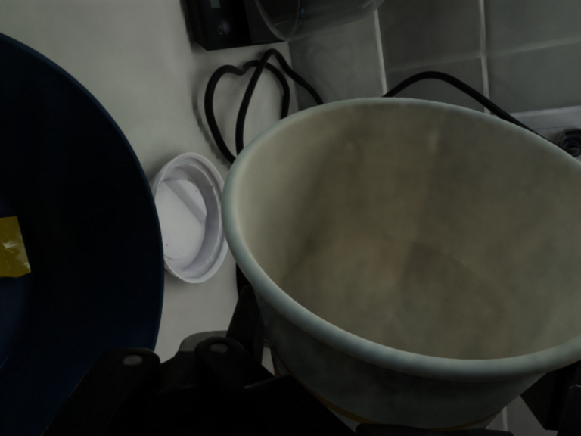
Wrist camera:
How far is point [121, 399] from me, looking through this camera? Round it. Write numbers in words.
ten centimetres
Order point [455, 300] and point [532, 138] by distance to the camera: which is closest?
point [532, 138]
which one is more distant point [361, 38] or point [569, 266]
point [361, 38]
From where this photo was taken, how far away is point [575, 273]? Round it. Write numbers in words.
twelve centimetres
how far is it point [532, 138] to point [569, 266]
Round it. Write numbers in words.
three centimetres
Point [578, 174] — depth? Round it. Write numbers in words.
twelve centimetres
